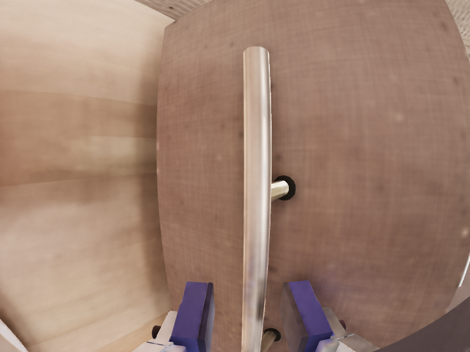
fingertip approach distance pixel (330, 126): 0.009m.
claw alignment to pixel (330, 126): 0.036m to the right, 0.078m up.
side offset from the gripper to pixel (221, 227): 0.014m to the left.
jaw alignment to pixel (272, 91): 0.013m to the right, 0.096m up.
